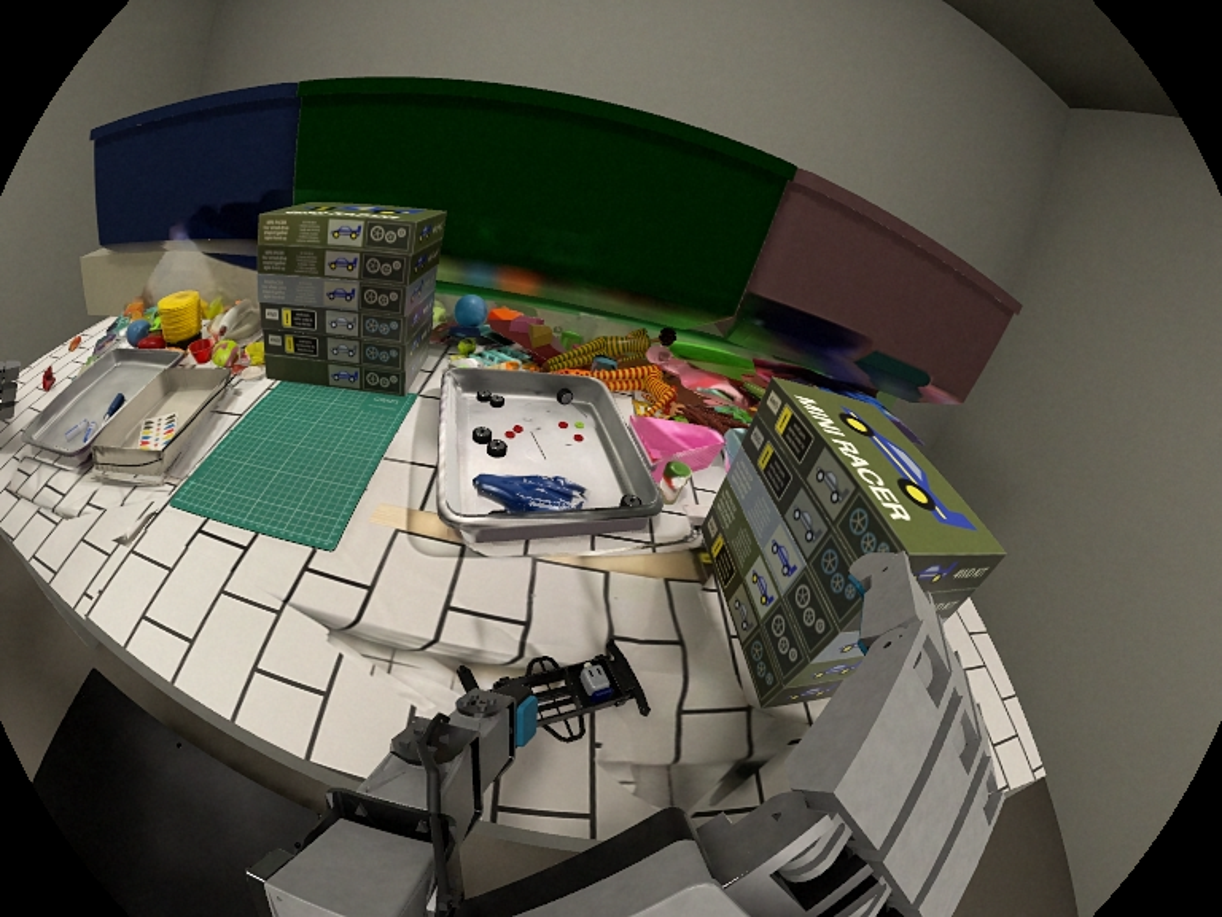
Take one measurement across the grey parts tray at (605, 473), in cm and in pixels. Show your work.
Physical size ~ 23.9 cm
Edges: (437, 455), (642, 455)
Apparent size = 642 - 437 = 205 px
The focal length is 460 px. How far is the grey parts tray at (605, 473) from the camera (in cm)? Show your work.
Distance = focal length * physical size / apparent size = 460 * 23.9 / 205 = 53.6 cm
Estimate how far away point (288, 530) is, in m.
0.36
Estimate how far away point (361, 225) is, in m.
0.44
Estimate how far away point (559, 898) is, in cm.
7.1
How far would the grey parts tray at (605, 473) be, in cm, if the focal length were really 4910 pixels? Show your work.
Distance = focal length * physical size / apparent size = 4910 * 23.9 / 205 = 572.4 cm
